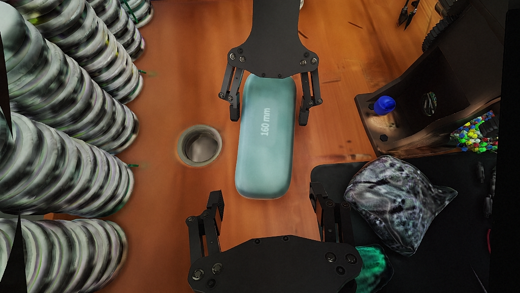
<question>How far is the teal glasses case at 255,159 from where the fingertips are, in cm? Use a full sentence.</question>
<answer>The Euclidean distance from the gripper fingertips to the teal glasses case at 255,159 is 5.1 cm.</answer>
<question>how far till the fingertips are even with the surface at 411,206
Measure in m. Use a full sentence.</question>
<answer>The approach-axis offset between the TCP and the surface at 411,206 is 0.013 m.</answer>
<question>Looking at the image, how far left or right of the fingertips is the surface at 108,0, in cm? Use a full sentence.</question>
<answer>Measured left/right from the fingertips, the surface at 108,0 sits 17.6 cm to the left.</answer>
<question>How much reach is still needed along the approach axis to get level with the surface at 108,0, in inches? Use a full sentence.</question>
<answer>The approach-axis offset between the TCP and the surface at 108,0 is 7.1 in.</answer>
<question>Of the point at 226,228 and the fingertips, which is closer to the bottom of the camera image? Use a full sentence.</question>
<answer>The point at 226,228 is nearer the bottom of the camera image than the fingertips.</answer>
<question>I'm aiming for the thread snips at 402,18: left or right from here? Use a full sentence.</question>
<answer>Horizontally, the thread snips at 402,18 is offset from the gripper to the right.</answer>
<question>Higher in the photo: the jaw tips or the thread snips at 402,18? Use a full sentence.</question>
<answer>The thread snips at 402,18 is higher in the photo.</answer>
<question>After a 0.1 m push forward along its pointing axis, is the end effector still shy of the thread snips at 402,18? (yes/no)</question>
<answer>Yes.</answer>
